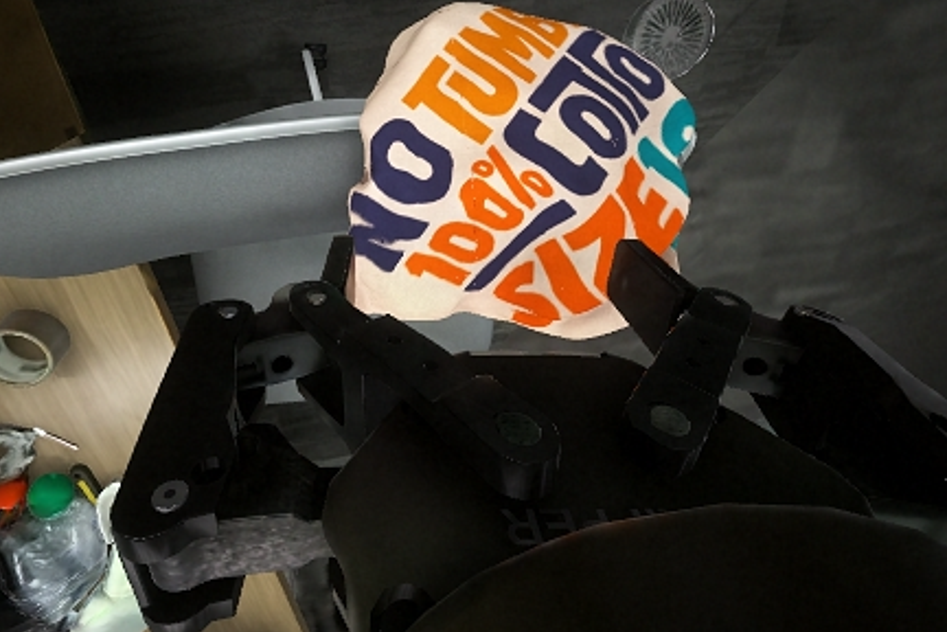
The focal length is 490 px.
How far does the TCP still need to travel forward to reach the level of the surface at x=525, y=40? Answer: 10.3 cm
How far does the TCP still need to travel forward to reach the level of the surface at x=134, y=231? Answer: 10.0 cm
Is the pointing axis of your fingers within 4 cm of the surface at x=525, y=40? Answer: no
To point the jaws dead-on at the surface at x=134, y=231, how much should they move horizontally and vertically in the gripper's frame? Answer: left 17.3 cm, then down 3.3 cm
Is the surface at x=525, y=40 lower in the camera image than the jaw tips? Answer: no
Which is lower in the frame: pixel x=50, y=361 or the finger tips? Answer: pixel x=50, y=361
